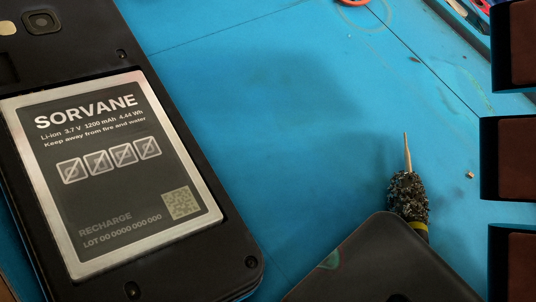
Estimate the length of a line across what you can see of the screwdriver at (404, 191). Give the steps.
True size ≈ 1.3 cm
Endpoints: (387, 196), (424, 186)
Apparent size = sqrt((424 - 387)^2 + (196 - 186)^2) = 38 px
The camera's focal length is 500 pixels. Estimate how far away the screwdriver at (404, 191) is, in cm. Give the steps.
Depth = focal length * true size / apparent size = 500 * 1.3 / 38 = 17.1 cm
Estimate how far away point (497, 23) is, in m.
0.151
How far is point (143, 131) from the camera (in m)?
0.143
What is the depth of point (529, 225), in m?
0.156
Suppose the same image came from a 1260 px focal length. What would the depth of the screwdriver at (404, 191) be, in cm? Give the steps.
Depth = focal length * true size / apparent size = 1260 * 1.3 / 38 = 43.1 cm
